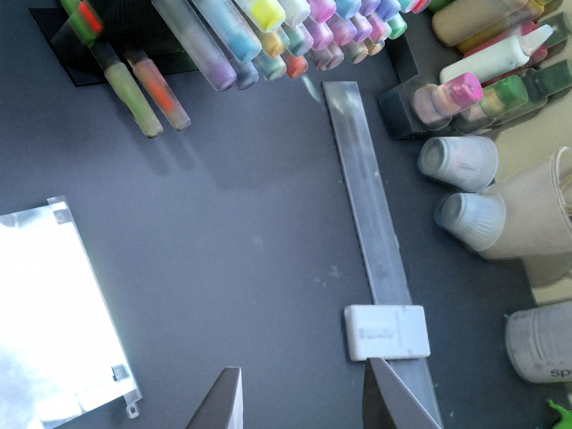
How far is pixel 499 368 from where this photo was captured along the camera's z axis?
20.07 inches

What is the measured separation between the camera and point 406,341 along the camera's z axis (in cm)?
41.8

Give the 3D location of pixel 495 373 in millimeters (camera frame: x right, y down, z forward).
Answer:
(175, 133, 504)

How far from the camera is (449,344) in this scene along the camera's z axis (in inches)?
18.56

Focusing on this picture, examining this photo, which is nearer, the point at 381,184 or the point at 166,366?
the point at 166,366

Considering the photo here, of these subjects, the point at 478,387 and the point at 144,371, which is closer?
the point at 144,371

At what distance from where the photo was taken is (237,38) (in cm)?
23.9

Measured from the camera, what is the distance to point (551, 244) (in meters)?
0.491

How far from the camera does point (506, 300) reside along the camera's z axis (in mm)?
551

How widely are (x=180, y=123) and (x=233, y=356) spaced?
0.426 feet

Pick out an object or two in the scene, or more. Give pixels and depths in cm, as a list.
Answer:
- small pale cup (478, 228): 49.1 cm
- clear ruler (384, 263): 44.2 cm
- red pen (136, 60): 30.3 cm
- paint bottle (443, 105): 48.3 cm

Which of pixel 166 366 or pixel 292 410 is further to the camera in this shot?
pixel 292 410

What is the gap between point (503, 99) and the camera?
1.645 feet

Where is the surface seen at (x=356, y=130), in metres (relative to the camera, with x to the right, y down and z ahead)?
(0.055, -0.065, 0.467)

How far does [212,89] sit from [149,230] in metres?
0.110

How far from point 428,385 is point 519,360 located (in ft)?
0.427

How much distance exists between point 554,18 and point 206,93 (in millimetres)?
332

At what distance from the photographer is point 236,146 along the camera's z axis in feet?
1.247
